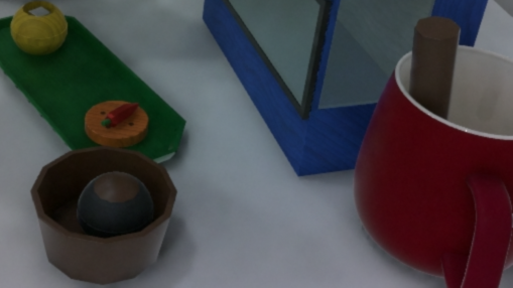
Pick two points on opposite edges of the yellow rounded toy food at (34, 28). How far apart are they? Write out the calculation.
Real size ≈ 3.5 cm
Edge pixels: (11, 28), (67, 28)
Size in the image = 67 - 11 = 56 px
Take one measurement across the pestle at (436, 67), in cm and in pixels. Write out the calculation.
Real size ≈ 1.9 cm
Edge pixels: (411, 64), (455, 70)
Size in the image = sqrt((455 - 411)^2 + (70 - 64)^2) = 44 px
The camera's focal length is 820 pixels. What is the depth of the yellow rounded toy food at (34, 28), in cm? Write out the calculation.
Distance = focal length * real size / size in the image = 820 * 3.5 / 56 = 51.2 cm
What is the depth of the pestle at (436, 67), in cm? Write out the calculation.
Distance = focal length * real size / size in the image = 820 * 1.9 / 44 = 35.4 cm
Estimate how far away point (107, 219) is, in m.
0.37
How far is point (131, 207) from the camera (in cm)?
37.6
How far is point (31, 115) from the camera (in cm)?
48.3
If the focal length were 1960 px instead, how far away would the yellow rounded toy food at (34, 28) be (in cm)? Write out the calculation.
Distance = focal length * real size / size in the image = 1960 * 3.5 / 56 = 122.5 cm
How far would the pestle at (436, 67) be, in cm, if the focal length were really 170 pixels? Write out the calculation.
Distance = focal length * real size / size in the image = 170 * 1.9 / 44 = 7.3 cm
